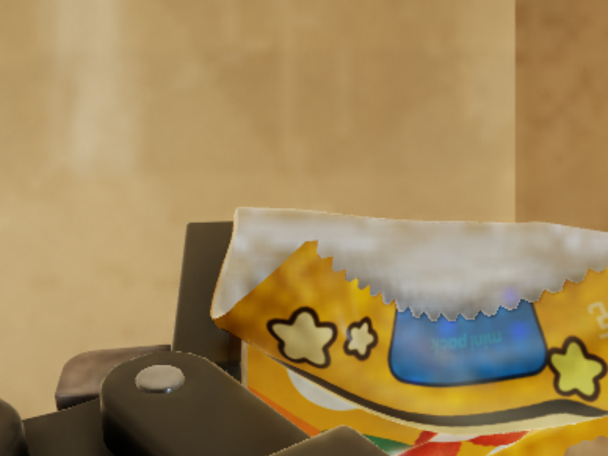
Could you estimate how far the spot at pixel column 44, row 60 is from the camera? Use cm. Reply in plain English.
The range from the camera to the spot at pixel column 44, row 60 is 34.0 cm.

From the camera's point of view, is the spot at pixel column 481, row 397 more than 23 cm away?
no

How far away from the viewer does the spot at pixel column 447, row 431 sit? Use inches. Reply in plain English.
The spot at pixel column 447, row 431 sits 5.2 in from the camera.

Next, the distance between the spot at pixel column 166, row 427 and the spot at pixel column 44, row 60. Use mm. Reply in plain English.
Measured point to point, the spot at pixel column 166, row 427 and the spot at pixel column 44, row 60 are 244 mm apart.

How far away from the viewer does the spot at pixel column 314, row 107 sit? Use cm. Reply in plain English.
The camera sees the spot at pixel column 314, row 107 at a depth of 37.1 cm.

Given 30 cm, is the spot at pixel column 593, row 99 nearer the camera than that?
no

